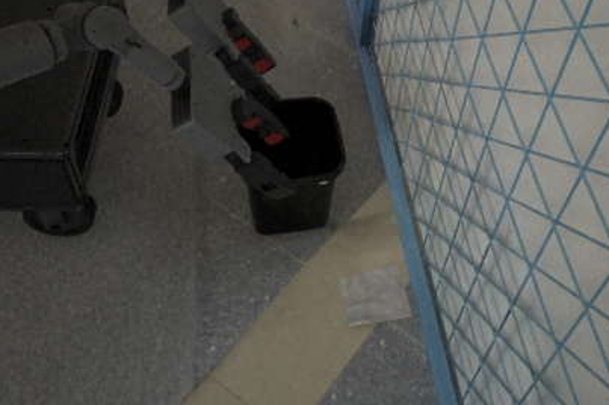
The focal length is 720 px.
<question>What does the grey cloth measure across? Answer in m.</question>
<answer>0.14 meters</answer>
